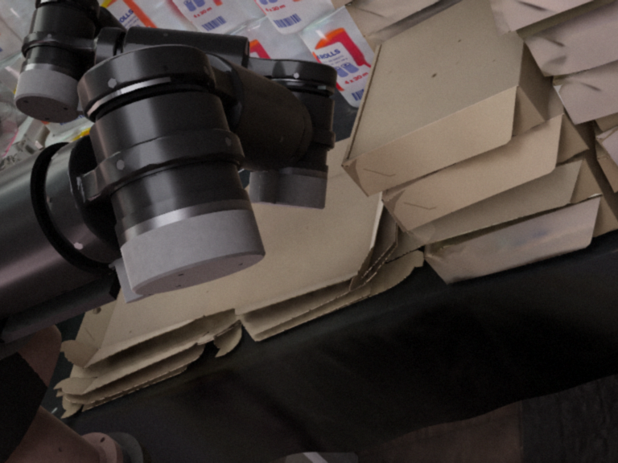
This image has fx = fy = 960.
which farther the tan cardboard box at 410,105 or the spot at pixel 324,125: the tan cardboard box at 410,105
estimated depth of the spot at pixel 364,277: 51.8 in
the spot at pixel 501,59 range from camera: 41.0 in
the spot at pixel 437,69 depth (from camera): 44.2 in
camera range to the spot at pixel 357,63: 62.8 in
